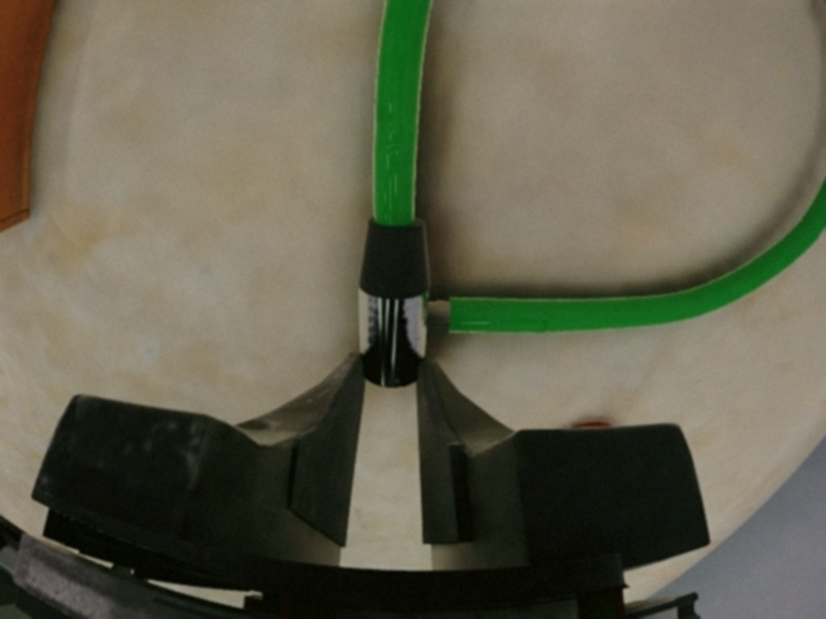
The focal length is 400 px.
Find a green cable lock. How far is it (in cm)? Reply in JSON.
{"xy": [389, 321], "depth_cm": 12.2}
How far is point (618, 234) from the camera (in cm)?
13.3
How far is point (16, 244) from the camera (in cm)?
12.6
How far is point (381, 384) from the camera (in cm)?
13.3
